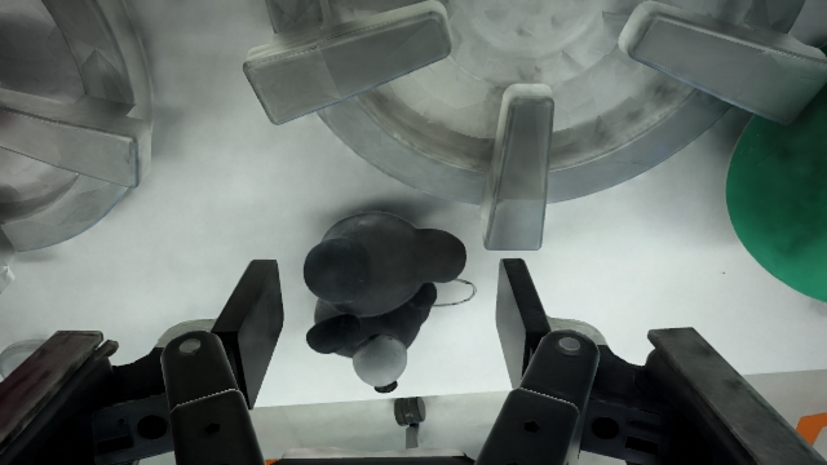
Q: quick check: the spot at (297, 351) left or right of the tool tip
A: The spot at (297, 351)? left.
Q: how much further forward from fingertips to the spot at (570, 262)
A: It's 3.6 cm.
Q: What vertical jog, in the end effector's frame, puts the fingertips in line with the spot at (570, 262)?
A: Go 1.5 cm down.
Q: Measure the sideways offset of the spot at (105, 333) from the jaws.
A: It comes to 11.8 cm to the left.
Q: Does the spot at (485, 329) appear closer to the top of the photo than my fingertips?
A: No.
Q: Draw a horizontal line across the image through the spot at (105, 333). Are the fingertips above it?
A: Yes.
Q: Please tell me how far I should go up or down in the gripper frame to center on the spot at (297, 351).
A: It's 6.5 cm down.
